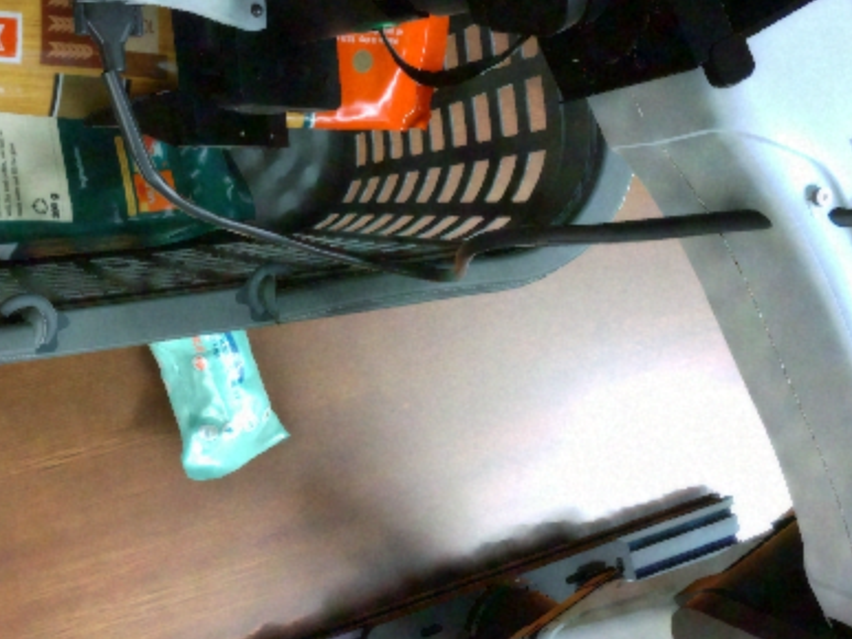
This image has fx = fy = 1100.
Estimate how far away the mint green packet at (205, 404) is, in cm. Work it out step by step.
Actual span ~ 5.7 cm
Edge pixels: (174, 413), (263, 389)
Apparent span = sqrt((263 - 174)**2 + (413 - 389)**2) = 92 px
Depth = focal length * actual span / apparent span = 1100 * 5.7 / 92 = 68.2 cm
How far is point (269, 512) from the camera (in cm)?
71.2
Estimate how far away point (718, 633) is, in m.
0.36
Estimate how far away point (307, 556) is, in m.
0.72
